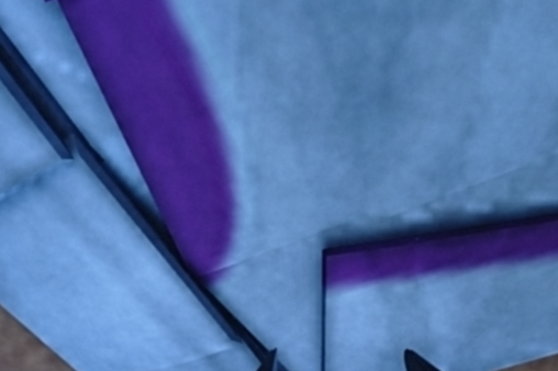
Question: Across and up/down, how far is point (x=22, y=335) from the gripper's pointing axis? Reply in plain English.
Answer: The sideways and vertical offset from the gripper's axis to point (x=22, y=335) is 137 millimeters to the left and 11 millimeters down.

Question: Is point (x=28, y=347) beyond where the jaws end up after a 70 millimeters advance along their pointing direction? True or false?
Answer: false

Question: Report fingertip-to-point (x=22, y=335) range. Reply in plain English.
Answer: The fingertips are 140 millimeters from point (x=22, y=335).

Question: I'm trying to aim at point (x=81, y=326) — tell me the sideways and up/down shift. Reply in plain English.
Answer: Approximately 97 millimeters to the left and 2 millimeters up.

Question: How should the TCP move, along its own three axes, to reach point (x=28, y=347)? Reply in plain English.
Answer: The fingertips will meet point (x=28, y=347) after a gripper-frame move of 137 millimeters to the left, 18 millimeters down and 32 millimeters forward.

